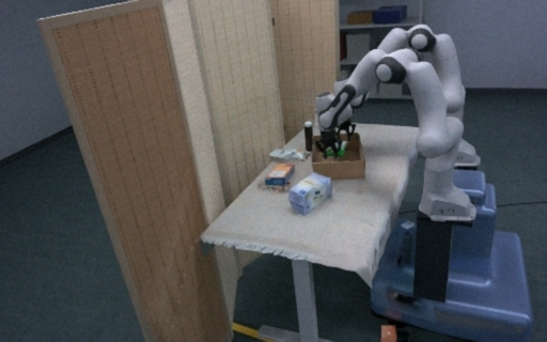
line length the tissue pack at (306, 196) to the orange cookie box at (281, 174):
0.30 m
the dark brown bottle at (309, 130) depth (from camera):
2.45 m
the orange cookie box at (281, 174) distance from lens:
2.16 m
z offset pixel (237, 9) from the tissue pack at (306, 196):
0.29 m
